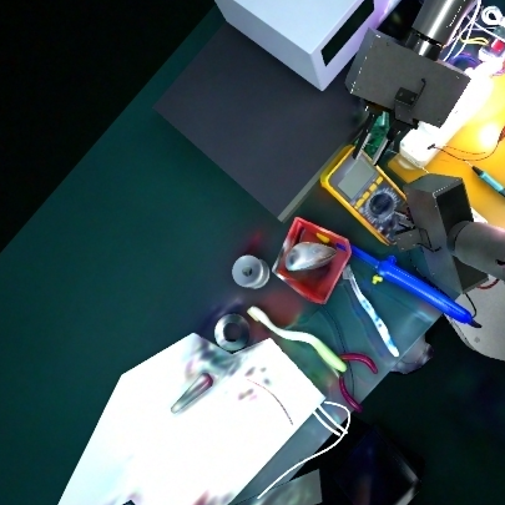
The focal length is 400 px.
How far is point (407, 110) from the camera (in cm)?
53.0
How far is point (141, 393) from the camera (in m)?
0.80
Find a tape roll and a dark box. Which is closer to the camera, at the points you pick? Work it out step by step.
Tape roll: at (241, 323), depth ≈ 76.6 cm
Dark box: at (369, 465), depth ≈ 125.6 cm
Compare the depths: 76.6 < 125.6
Closer: tape roll
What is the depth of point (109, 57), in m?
1.83
